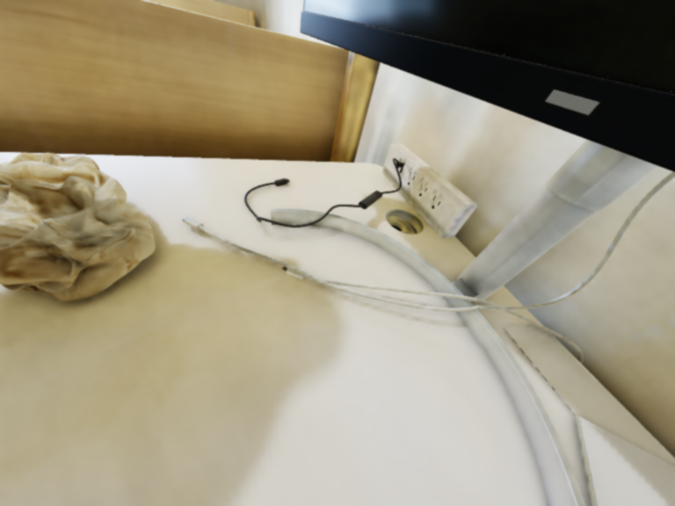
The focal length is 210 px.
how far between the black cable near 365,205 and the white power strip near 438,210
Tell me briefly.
roughly 126 millimeters
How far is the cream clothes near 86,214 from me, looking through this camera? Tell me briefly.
Roughly 188 millimeters.
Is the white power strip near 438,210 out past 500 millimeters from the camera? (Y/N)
N
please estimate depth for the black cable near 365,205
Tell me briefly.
It's about 318 millimeters away.
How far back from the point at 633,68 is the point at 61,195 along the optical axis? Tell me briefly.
The gap is 128 millimeters.
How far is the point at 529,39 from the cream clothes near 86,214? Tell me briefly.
It's about 328 millimeters.
